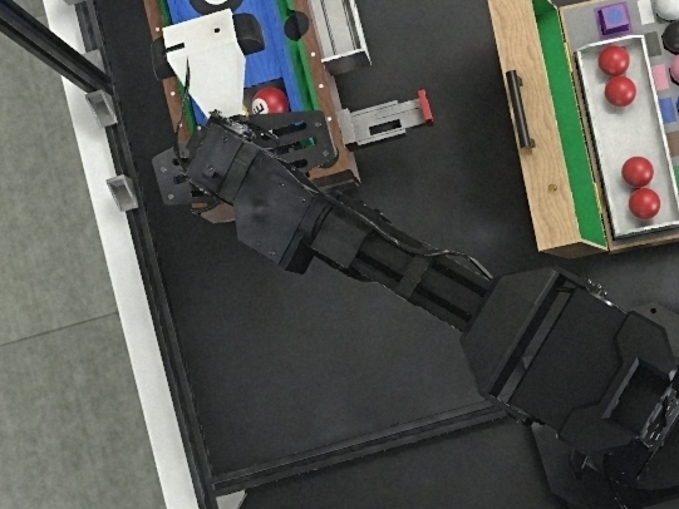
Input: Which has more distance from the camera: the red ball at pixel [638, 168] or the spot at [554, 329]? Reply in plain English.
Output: Seen from the camera, of the spot at [554, 329] and the red ball at pixel [638, 168] the further one is the red ball at pixel [638, 168].
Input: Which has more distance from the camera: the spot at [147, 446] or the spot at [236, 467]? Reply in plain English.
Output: Seen from the camera, of the spot at [236, 467] and the spot at [147, 446] the further one is the spot at [147, 446].
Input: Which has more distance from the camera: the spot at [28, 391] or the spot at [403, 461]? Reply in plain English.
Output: Seen from the camera, of the spot at [403, 461] and the spot at [28, 391] the further one is the spot at [28, 391].
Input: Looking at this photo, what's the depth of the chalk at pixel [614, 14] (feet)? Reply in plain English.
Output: The z-distance from the camera to the chalk at pixel [614, 14] is 4.4 feet.
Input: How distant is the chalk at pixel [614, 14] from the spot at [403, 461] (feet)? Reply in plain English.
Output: As the crow flies, the spot at [403, 461] to the chalk at pixel [614, 14] is 1.6 feet.
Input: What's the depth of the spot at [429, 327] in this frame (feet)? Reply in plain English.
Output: The camera is separated from the spot at [429, 327] by 4.5 feet.
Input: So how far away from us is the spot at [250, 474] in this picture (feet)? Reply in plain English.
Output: The depth of the spot at [250, 474] is 4.5 feet.
